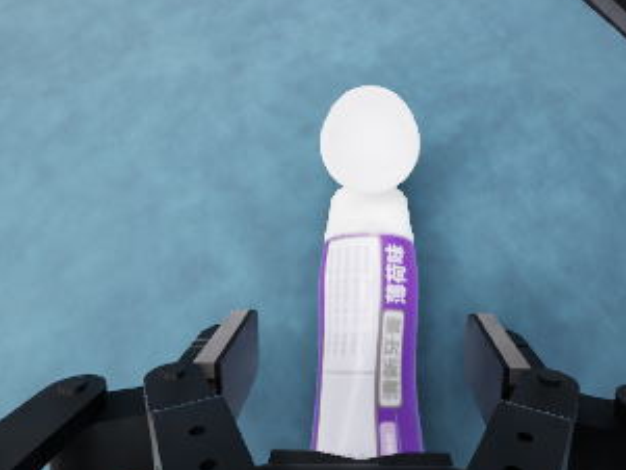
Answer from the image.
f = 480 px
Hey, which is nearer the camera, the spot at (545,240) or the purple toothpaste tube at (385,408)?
purple toothpaste tube at (385,408)
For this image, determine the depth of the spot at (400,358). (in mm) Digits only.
151
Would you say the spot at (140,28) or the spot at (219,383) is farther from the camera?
spot at (140,28)
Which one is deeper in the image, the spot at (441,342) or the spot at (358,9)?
spot at (358,9)
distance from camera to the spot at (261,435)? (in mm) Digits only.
177
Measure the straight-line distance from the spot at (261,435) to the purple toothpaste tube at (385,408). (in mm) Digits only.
55
